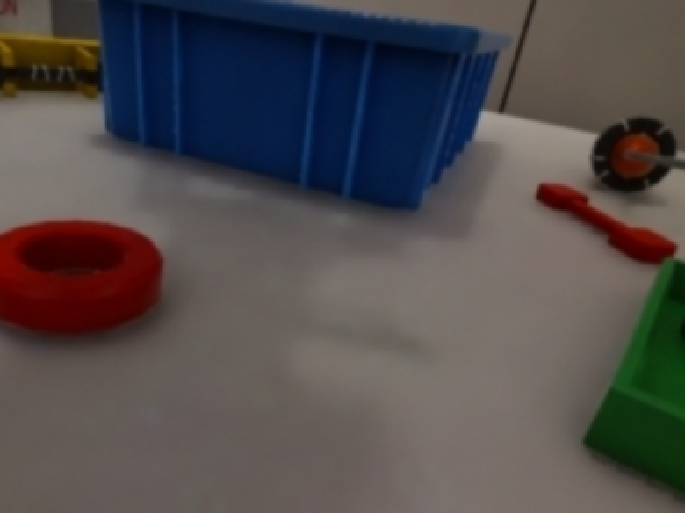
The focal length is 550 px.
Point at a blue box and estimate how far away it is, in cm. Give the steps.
Pixel: (348, 141)
Edges: (264, 175), (291, 0)
Size in the image = sqrt((291 - 264)^2 + (175 - 0)^2) = 177 px
Physical size ≈ 7.3 cm
Distance from the camera = focal length * physical size / size in the image = 550 * 7.3 / 177 = 22.7 cm
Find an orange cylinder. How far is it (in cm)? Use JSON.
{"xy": [641, 146], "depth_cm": 30.7}
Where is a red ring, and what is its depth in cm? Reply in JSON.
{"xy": [20, 259], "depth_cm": 13.3}
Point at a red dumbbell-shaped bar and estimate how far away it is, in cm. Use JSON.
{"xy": [627, 243], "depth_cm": 22.8}
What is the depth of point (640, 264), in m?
0.223
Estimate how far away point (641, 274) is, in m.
0.213
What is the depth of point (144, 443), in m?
0.099
